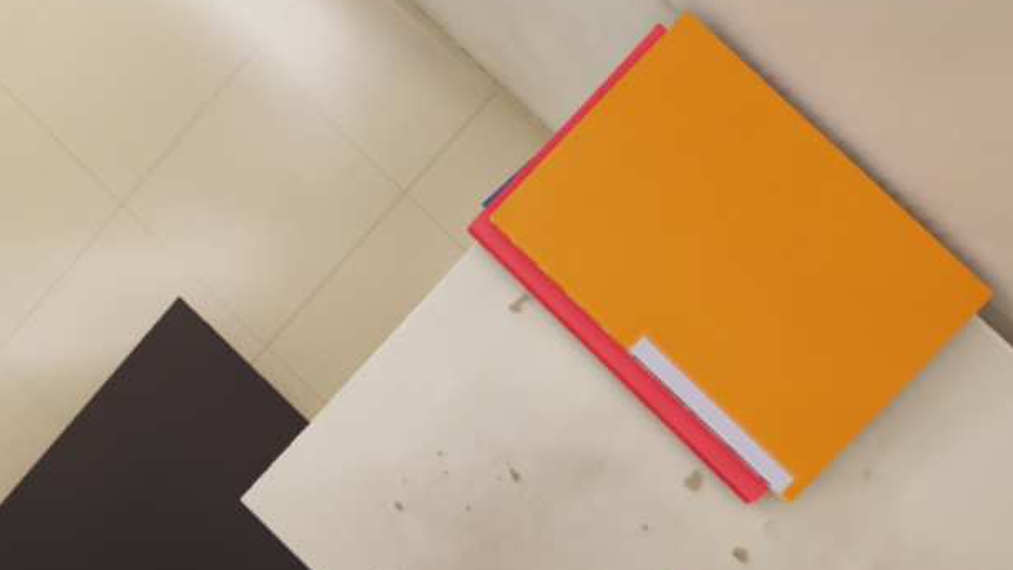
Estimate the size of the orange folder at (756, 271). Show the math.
Real span: about 35.0 cm
Edges: (588, 111), (891, 400)
Span in pixels = sqrt((891 - 588)^2 + (400 - 111)^2) = 419 px
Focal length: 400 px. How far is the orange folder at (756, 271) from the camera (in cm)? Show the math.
Distance = focal length * real span / span in pixels = 400 * 35.0 / 419 = 33.4 cm
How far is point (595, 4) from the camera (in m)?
0.447
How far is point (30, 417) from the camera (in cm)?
119.7
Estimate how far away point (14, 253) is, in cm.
118.9
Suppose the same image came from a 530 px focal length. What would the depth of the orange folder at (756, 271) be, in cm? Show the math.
Distance = focal length * real span / span in pixels = 530 * 35.0 / 419 = 44.3 cm
